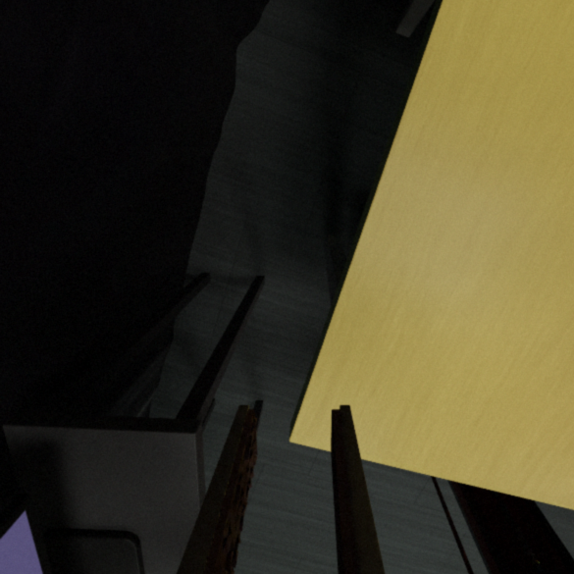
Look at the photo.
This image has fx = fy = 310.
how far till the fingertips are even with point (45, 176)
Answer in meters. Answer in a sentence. The approach depth from the fingertips to point (45, 176) is about 0.303 meters.
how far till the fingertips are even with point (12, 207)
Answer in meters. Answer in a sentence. The approach depth from the fingertips to point (12, 207) is about 0.262 meters.
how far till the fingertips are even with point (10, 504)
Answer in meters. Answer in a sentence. The approach depth from the fingertips to point (10, 504) is about 0.144 meters.
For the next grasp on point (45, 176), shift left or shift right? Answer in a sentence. Relative to the gripper, point (45, 176) is on the left.
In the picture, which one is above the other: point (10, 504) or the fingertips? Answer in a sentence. The fingertips appear above point (10, 504) in the picture.
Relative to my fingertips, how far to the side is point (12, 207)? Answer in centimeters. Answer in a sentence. Relative to the jaws, the side-to-side position of point (12, 207) is 33.4 centimeters left.
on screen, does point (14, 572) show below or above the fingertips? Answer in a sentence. In the photo, point (14, 572) is below the fingertips.
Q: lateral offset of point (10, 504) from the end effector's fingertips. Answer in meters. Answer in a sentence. With respect to the gripper tips, the lateral displacement of point (10, 504) is 0.310 meters left.
